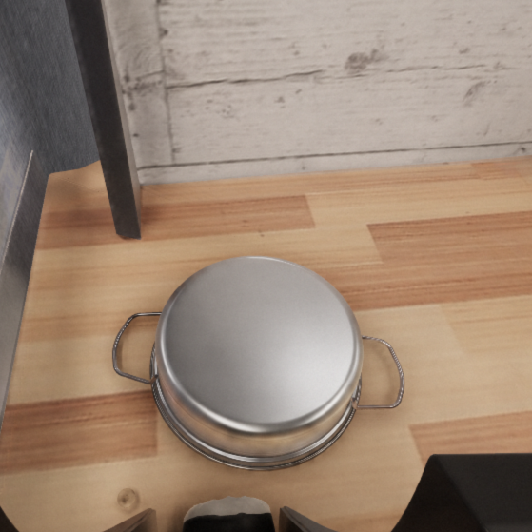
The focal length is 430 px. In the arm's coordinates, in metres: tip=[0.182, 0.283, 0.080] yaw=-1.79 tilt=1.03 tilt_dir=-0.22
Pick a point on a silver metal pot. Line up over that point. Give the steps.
Silver metal pot: pixel (214, 362)
Going straight down, the gripper lands at: (218, 527)
Error right in the picture ≈ -0.002 m
Error up in the picture ≈ 0.054 m
Picture right, in the arm's axes = (cos(yaw), sin(yaw)) = (cos(-1.79), sin(-1.79)) = (-0.217, -0.976)
Picture up, in the arm's axes = (-sin(yaw), cos(yaw)) = (0.976, -0.217)
Move = error right × picture right + error up × picture up = -0.002 × (-0.217, -0.976) + 0.054 × (0.976, -0.217) = (0.053, -0.010) m
Goal = tip + move = (0.182, 0.283) + (0.053, -0.010) = (0.235, 0.273) m
Length of the move = √(0.053² + (-0.010)²) = 0.054 m
Already lined up (within 0.02 m)? 0.054 ≥ 0.02, so no
